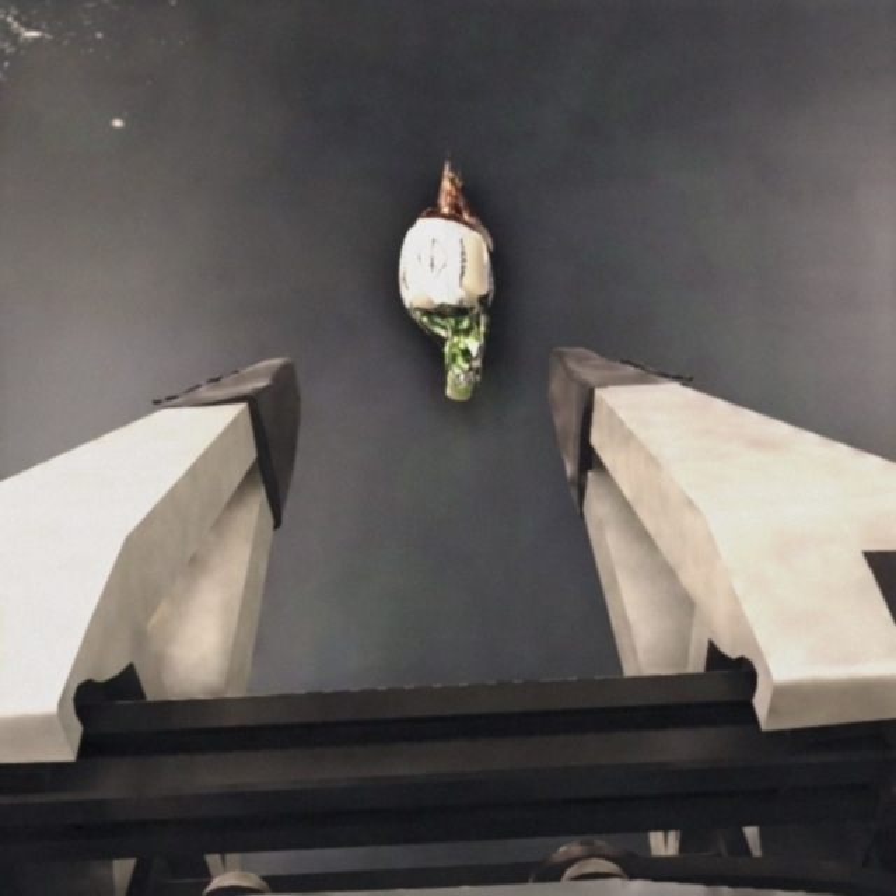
**Question:** What is the projected distance from the fingertips to the candy seen at (457,217) along the approach direction?
1. 0.04 metres
2. 0.06 metres
3. 0.02 metres
4. 0.09 metres
**Answer:** 4

**Question:** Hey, is the hand aimed at pixel (198,146) to within about 0.03 metres?
1. Yes
2. No
**Answer:** 2

**Question:** Figure out the distance from the fingertips to pixel (41,28).
1. 0.20 metres
2. 0.12 metres
**Answer:** 1

**Question:** how far away is pixel (336,632) from the camera in this shot
1. 0.03 metres
2. 0.21 metres
3. 0.06 metres
4. 0.11 metres
**Answer:** 2

**Question:** Tell me how much farther the gripper must advance to line up with pixel (198,146).
1. 0.07 metres
2. 0.13 metres
**Answer:** 2

**Question:** What's the left-right separation from the fingertips to pixel (336,632)? Round it.
**Answer:** 0.02 metres to the left

